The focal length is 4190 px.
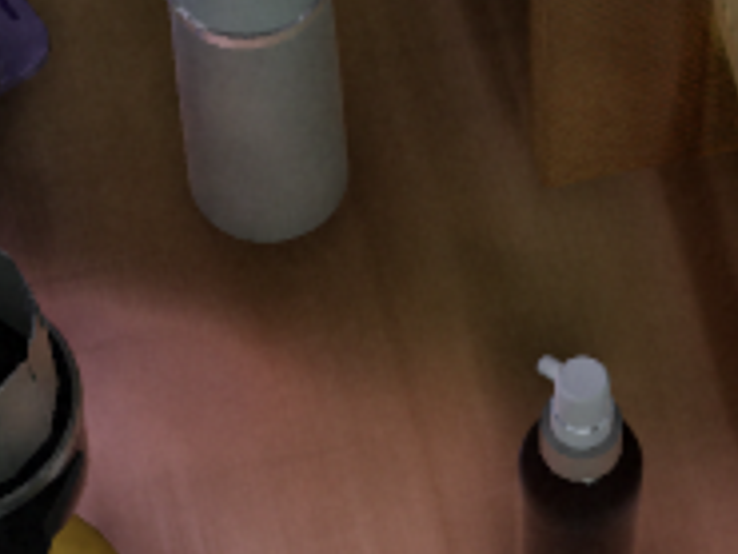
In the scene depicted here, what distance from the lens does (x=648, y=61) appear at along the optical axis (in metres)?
1.181

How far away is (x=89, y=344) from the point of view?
1.214 m

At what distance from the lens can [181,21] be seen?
1.133m

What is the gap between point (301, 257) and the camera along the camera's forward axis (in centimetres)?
122.5

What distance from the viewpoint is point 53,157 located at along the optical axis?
1244mm

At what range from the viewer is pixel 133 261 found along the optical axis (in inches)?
48.29

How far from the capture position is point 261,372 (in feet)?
3.963

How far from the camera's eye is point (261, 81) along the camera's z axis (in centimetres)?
114.6
